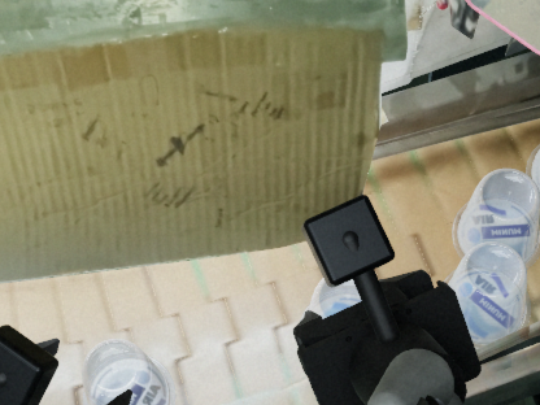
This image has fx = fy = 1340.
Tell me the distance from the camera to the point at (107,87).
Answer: Around 80.9cm.
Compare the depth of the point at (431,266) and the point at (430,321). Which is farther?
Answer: The point at (431,266).
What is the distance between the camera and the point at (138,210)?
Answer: Around 86.1cm.
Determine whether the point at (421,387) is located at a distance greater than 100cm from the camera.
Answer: No.
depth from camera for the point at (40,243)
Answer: Around 86.3cm.
